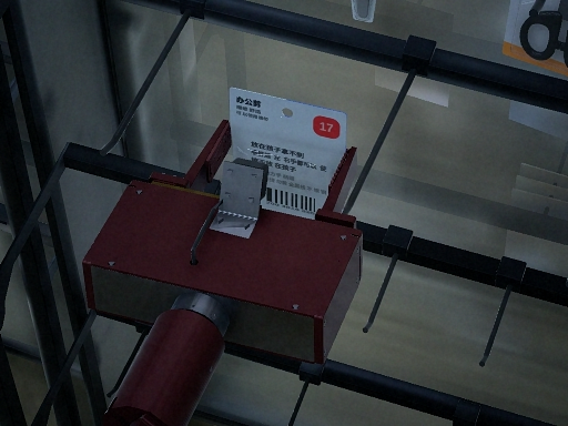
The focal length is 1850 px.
If I'm looking through this camera, how far away is the surface at [212, 286] in cm? Roughly is fine. Reply in plain English.
The z-distance from the camera to the surface at [212, 286] is 115 cm.
camera to the surface at [176, 216] distance pls
(in cm) Roughly is fine. Reply in plain English.
The image puts the surface at [176, 216] at a depth of 120 cm.
Find the depth of the surface at [307, 322]. (in cm) Roughly is fine. Reply in plain English.
Measured from the camera, the surface at [307, 322] is 114 cm away.
How far is the surface at [307, 322] away from the surface at [256, 318] in cm? Roughly is fine. Reply in plain English.
The segment joining the surface at [307, 322] and the surface at [256, 318] has a length of 3 cm.
Less than 58 cm from the camera: is that where the surface at [222, 213] is?
No
Are the camera and the surface at [261, 172] less than 290 cm apart?
Yes
Where along the depth axis is the surface at [256, 318], counting from the camera in cm? Roughly is fine. Reply in plain English.
The camera depth at the surface at [256, 318] is 115 cm.
Is the surface at [254, 119] more distant from the camera than 70 cm?
Yes
